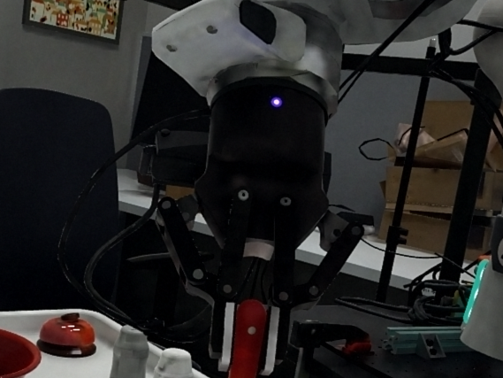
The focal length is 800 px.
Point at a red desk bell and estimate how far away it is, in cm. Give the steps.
Location: (69, 342)
Edges: (38, 335), (94, 335)
Span in the image = 94 − 38 = 56 px
Actual span ≈ 6.5 cm
Distance from the camera = focal length × actual span ÷ span in the image = 800 × 6.5 ÷ 56 = 92.9 cm
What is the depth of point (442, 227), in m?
2.324
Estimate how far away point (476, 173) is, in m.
1.121
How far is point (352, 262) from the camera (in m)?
1.941
